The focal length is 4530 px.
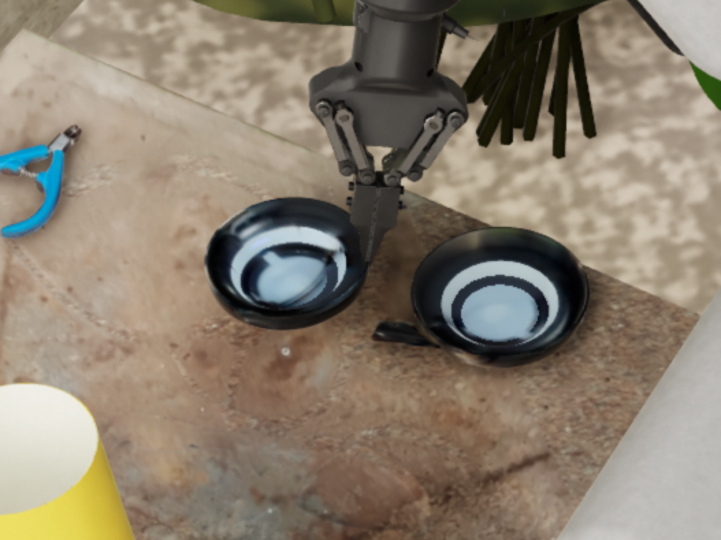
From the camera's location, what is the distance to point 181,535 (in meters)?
2.611

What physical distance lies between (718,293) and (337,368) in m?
0.696

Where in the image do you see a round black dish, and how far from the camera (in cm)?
(300, 249), 271.7 cm

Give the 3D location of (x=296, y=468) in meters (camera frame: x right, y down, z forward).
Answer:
(-0.037, 0.116, 2.639)

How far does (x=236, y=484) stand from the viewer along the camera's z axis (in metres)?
2.633

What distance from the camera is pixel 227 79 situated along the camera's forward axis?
13.026ft

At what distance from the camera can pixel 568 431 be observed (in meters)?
2.651

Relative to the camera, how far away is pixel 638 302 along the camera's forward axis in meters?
2.718

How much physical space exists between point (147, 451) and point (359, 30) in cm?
27.9

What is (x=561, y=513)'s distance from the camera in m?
2.610

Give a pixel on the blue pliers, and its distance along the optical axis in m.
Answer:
[52, 189], 2.787 m

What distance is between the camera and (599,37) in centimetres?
398.1

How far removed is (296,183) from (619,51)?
1209 millimetres

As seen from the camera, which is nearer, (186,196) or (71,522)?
(71,522)

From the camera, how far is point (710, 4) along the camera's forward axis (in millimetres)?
1760

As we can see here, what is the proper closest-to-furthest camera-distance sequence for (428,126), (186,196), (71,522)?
(71,522) < (428,126) < (186,196)

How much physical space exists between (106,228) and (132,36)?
4.091 feet

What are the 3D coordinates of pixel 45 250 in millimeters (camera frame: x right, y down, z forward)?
(-192, -12, 2766)
